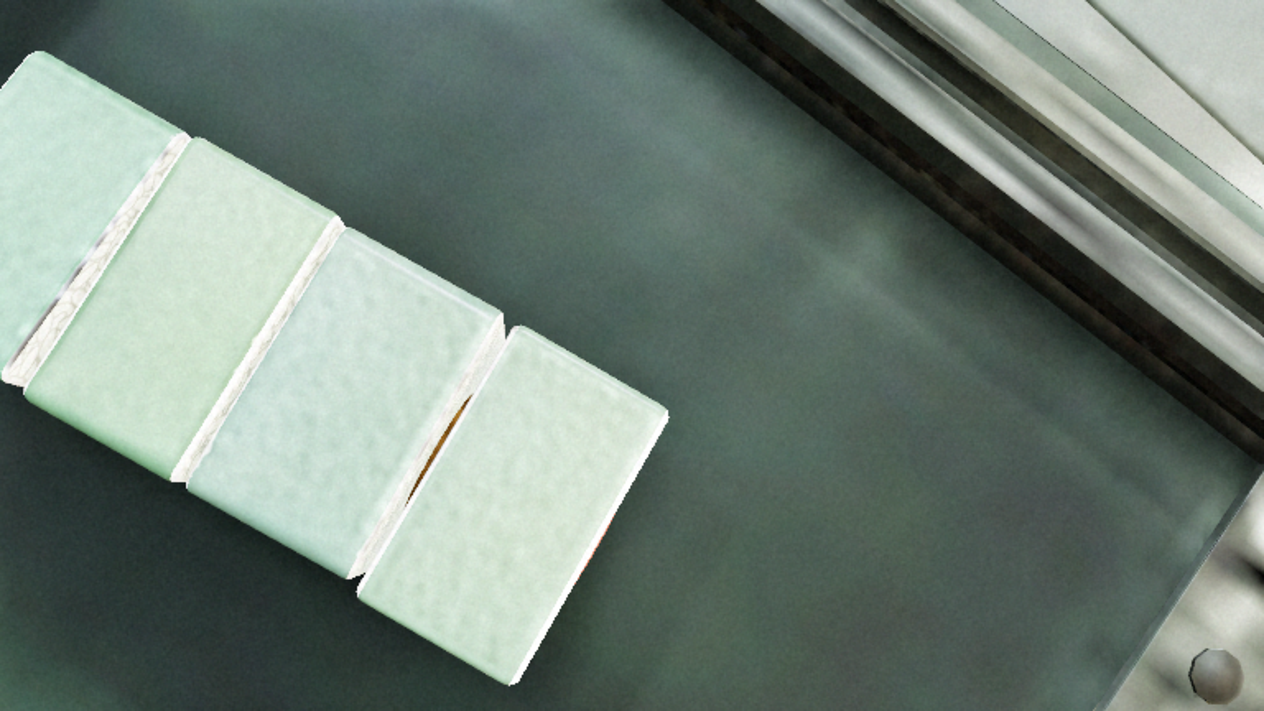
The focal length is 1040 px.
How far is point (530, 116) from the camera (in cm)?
16.8
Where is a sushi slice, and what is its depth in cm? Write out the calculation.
Pixel: (481, 506)
Endpoints: (432, 642), (594, 367)
Apparent size = sqrt((594 - 432)^2 + (642 - 367)^2) = 319 px
True size: about 3.7 cm
Distance = focal length * true size / apparent size = 1040 * 3.7 / 319 = 12.1 cm
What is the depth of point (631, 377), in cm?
16.3
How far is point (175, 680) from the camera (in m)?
0.15
